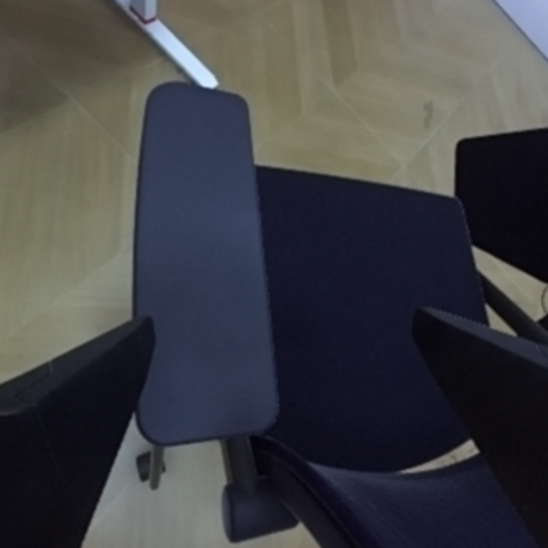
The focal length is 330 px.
fingers to pixel (371,360) forward along the gripper's axis (mm) ... 252
fingers to pixel (432,473) forward along the gripper's axis (mm) ... 137
fingers to pixel (173,435) forward along the gripper's axis (mm) ... 20
pixel (173,435) lateral offset from the gripper axis (mm; positive means right) ... -49
offset from gripper axis to pixel (371,360) (mm; count right and up as positive) ... (141, -199)
end effector aim correction toward pixel (432,473) (mm; positive means right and up) ... (172, -258)
